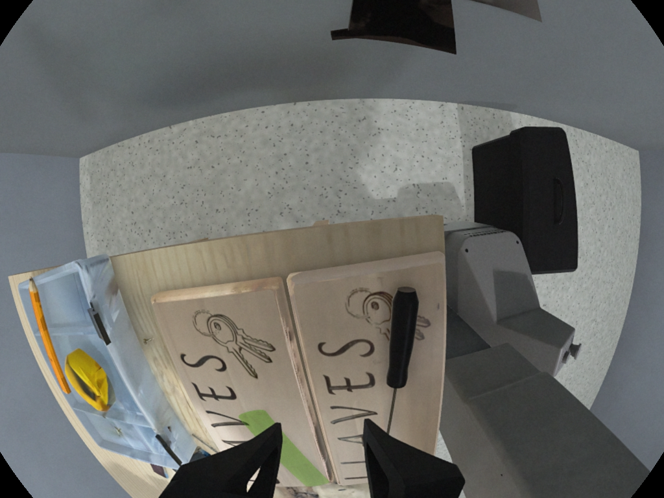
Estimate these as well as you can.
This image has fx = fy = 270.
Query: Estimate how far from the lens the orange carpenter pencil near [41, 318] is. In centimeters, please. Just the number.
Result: 17.7
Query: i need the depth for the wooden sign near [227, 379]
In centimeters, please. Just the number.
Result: 21.8
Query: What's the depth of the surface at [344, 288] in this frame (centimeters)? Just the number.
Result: 20.3
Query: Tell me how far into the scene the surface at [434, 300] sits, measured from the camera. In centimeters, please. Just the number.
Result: 20.6
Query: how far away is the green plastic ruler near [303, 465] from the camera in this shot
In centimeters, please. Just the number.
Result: 24.2
